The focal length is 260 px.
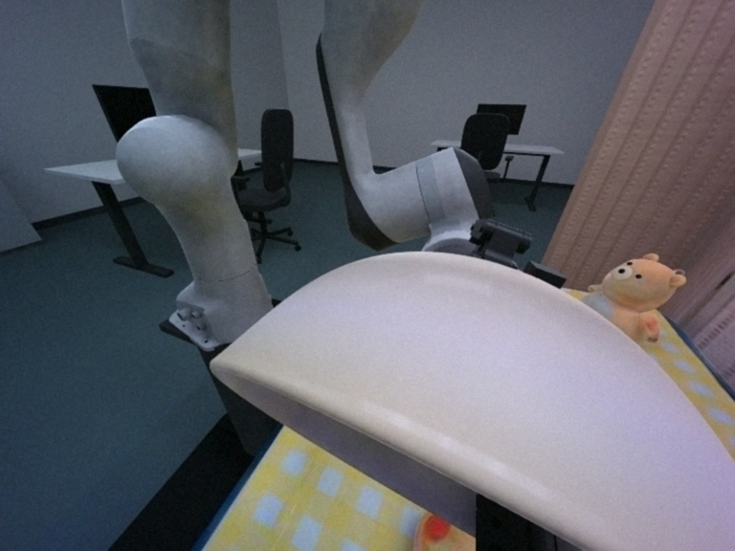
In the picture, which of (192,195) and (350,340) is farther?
(192,195)

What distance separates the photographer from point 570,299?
1.85 inches

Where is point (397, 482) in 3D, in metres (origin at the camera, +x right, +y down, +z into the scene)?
(0.013, 0.088, 0.112)

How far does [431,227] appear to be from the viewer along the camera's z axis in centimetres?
32.1

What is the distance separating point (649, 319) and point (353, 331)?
0.68 metres

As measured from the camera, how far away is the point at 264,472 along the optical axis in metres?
0.35

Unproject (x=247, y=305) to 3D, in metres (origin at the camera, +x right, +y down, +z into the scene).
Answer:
(-0.232, 0.058, 0.510)

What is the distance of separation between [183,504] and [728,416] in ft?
4.39

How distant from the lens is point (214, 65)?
331 millimetres

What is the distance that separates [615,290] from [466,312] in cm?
66.3

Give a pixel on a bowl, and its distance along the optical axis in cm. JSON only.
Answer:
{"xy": [373, 362], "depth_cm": 3.2}

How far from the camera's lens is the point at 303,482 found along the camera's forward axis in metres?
0.34

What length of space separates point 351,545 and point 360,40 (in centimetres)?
53.7

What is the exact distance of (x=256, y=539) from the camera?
0.30 m

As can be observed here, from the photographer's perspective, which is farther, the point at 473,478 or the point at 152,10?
the point at 152,10

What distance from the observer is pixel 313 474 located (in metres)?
0.35

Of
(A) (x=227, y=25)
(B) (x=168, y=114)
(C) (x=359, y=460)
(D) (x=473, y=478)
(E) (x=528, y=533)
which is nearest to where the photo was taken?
(D) (x=473, y=478)

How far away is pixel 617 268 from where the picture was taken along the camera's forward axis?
515 millimetres
